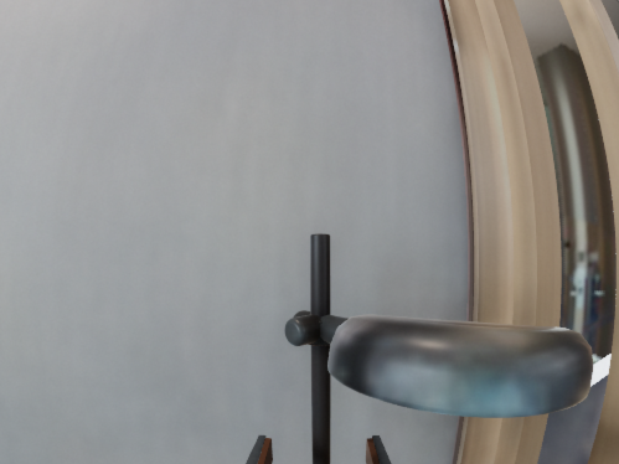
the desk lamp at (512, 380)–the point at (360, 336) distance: 44 millimetres
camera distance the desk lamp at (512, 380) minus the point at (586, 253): -270 millimetres
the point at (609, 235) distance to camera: 359 millimetres
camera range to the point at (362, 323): 100 millimetres
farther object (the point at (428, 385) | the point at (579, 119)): The point at (579, 119)
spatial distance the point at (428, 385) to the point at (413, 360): 7 millimetres
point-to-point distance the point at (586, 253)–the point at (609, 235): 90 millimetres
